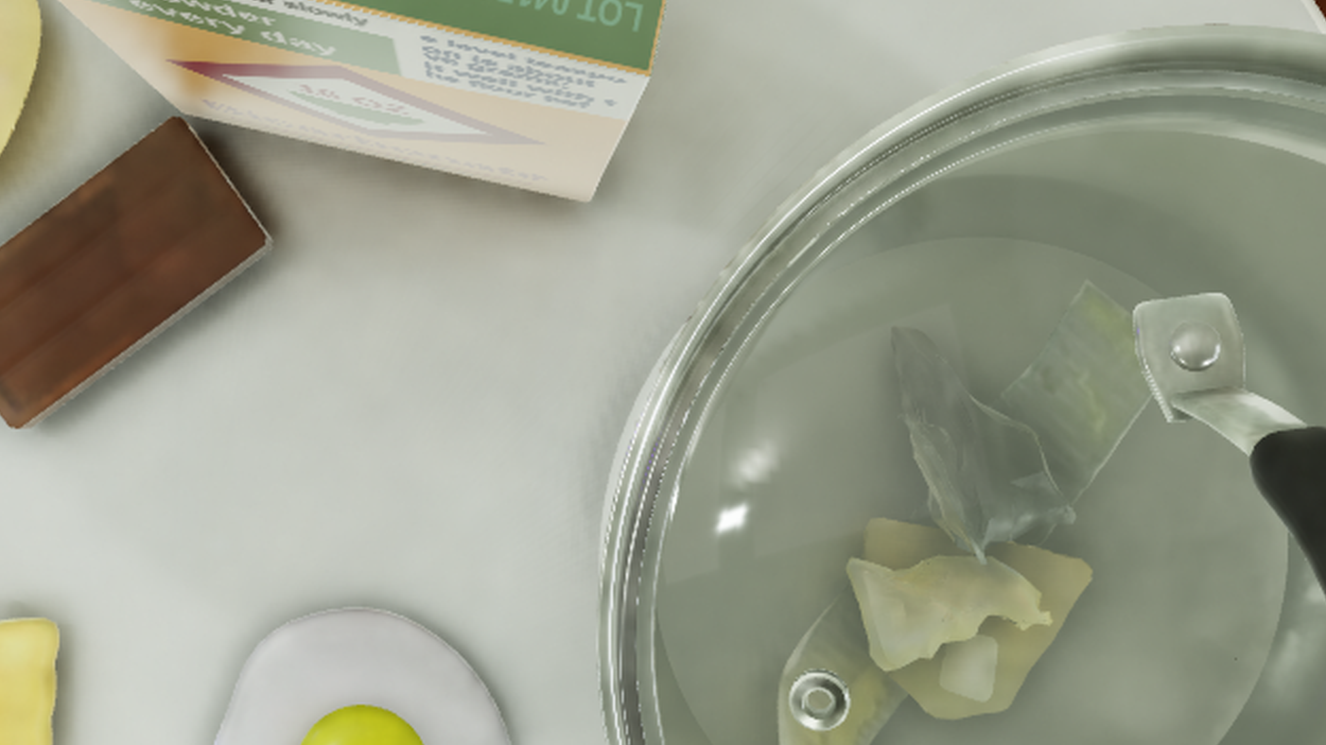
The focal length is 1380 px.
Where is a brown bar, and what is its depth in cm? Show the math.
Location: (92, 317)
Opposite edges: (49, 208), (148, 341)
Span in the image = √((148 - 49)² + (341 - 208)²) = 166 px
Physical span ≈ 3.4 cm
Distance from the camera = focal length × physical span / span in the image = 1380 × 3.4 / 166 = 28.3 cm
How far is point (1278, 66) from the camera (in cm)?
20.4
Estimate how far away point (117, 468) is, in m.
0.30
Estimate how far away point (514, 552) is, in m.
0.30
